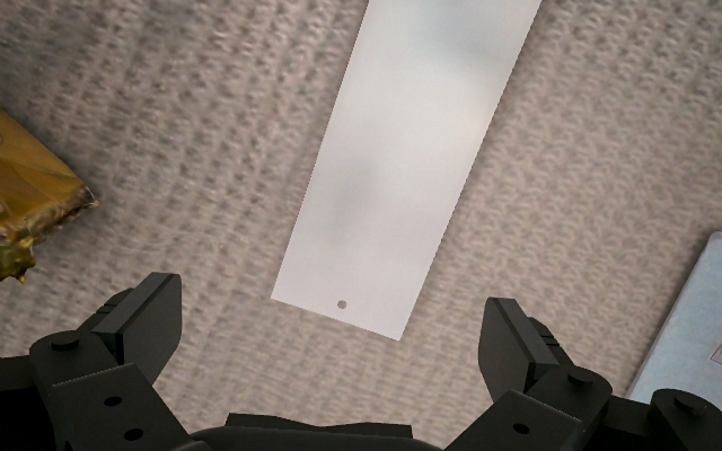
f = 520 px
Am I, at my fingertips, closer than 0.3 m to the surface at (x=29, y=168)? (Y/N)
Y

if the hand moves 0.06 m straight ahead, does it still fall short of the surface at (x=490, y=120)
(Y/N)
Y

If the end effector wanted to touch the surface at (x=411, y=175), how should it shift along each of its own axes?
0.030 m to the right, 0.023 m up and 0.083 m forward

